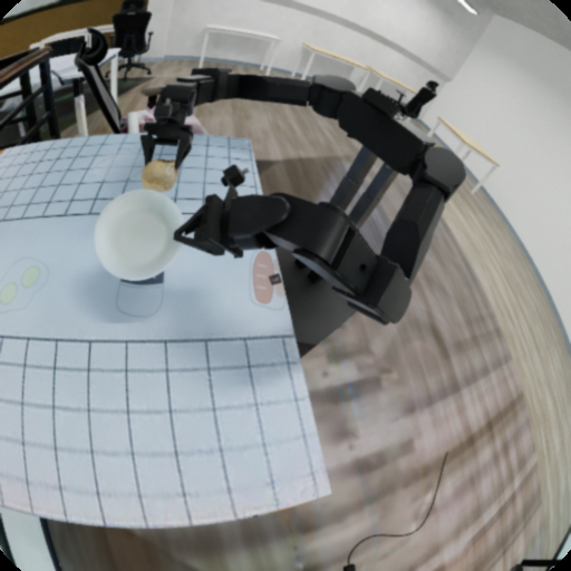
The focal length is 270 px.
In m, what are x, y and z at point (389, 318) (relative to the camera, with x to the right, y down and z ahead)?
(0.190, 0.060, 0.460)

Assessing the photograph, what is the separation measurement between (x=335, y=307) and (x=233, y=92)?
3.232ft

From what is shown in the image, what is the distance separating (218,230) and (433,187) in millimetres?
485

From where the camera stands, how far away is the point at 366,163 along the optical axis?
0.802 meters

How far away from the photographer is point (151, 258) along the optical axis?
0.395m

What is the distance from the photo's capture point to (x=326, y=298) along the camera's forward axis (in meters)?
1.249

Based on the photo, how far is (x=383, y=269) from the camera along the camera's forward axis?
1.349ft

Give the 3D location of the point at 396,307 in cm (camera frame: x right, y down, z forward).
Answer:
(20.4, 4.0, 46.3)

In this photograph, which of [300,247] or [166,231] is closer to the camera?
[300,247]

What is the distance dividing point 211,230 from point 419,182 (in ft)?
1.626

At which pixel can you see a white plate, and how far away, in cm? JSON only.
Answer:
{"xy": [133, 225], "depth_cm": 39.1}

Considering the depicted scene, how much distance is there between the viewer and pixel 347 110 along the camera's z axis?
0.621 meters

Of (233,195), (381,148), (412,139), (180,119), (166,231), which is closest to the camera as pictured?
(233,195)

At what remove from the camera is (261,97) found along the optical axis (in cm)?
66.6

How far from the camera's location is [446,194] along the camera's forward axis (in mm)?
523

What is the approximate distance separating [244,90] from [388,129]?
45.7 cm

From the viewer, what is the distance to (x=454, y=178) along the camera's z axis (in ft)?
1.676

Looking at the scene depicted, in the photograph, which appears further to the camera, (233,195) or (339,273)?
(233,195)
